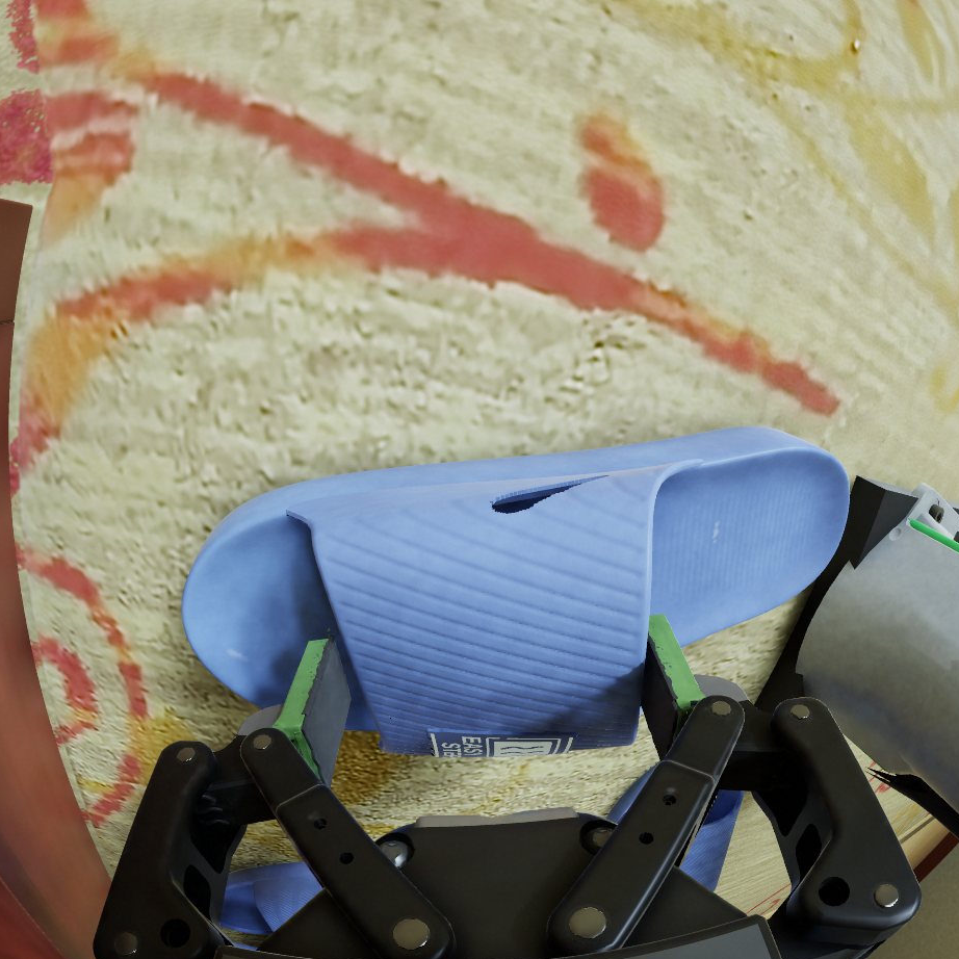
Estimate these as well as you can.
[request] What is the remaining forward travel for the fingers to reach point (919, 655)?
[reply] 0.014m
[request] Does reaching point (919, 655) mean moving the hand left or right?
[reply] right
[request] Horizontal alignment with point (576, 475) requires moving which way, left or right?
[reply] right
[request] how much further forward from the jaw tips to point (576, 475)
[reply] 0.025m
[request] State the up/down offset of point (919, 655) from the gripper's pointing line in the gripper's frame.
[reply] down 0.051m
